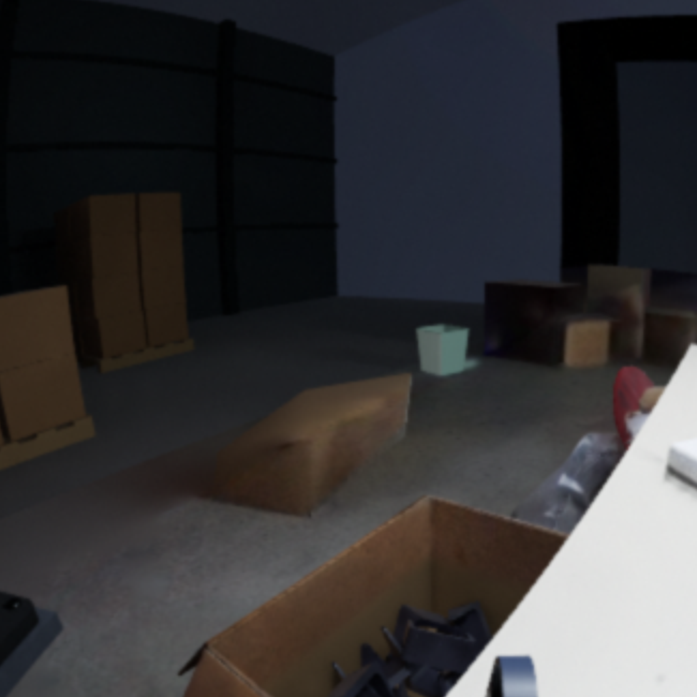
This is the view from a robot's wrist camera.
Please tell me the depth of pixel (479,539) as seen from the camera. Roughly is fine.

1.03 meters

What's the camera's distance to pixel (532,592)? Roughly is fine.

0.24 meters

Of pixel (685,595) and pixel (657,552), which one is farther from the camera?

Pixel (657,552)

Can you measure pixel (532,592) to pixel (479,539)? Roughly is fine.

0.86 meters

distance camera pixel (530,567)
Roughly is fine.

0.96 meters

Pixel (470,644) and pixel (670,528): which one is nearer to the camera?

Pixel (670,528)

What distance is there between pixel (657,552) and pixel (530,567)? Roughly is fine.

0.79 meters

